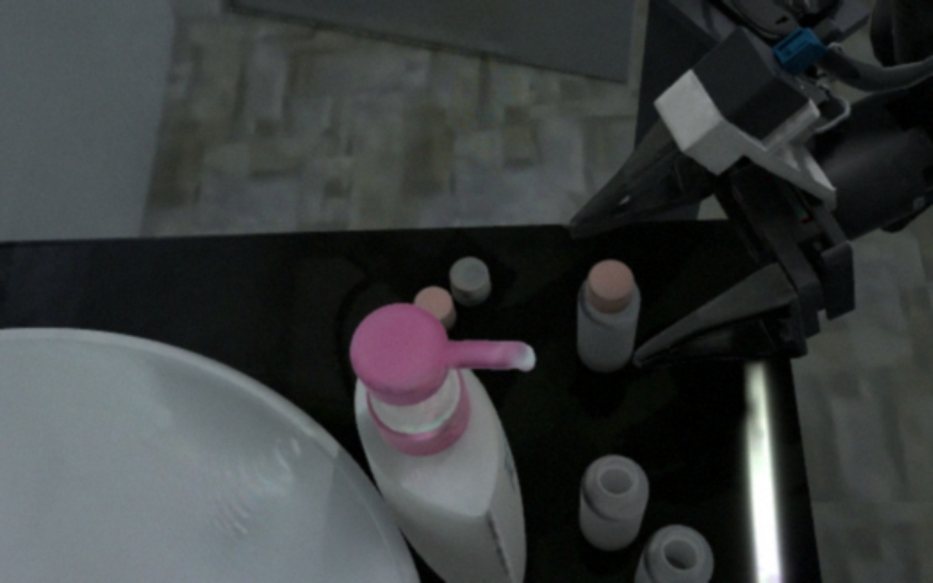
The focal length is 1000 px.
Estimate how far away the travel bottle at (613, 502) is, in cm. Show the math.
True size ≈ 3.1 cm
Opposite edges: (580, 501), (645, 504)
Size in the image = √((645 − 580)² + (504 − 501)²) = 65 px
Distance from the camera = focal length × true size ÷ size in the image = 1000 × 3.1 ÷ 65 = 47.7 cm
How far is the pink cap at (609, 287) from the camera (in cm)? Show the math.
True size ≈ 2.7 cm
Opposite edges: (606, 313), (613, 261)
Size in the image = √((613 − 606)² + (313 − 261)²) = 52 px
Distance from the camera = focal length × true size ÷ size in the image = 1000 × 2.7 ÷ 52 = 51.9 cm
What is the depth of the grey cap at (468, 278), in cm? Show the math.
True size ≈ 3.0 cm
Opposite edges: (465, 258), (474, 305)
Size in the image = √((474 − 465)² + (305 − 258)²) = 48 px
Distance from the camera = focal length × true size ÷ size in the image = 1000 × 3.0 ÷ 48 = 62.5 cm
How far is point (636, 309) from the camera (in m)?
0.52
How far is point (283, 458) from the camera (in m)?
0.46
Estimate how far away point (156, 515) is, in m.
0.53
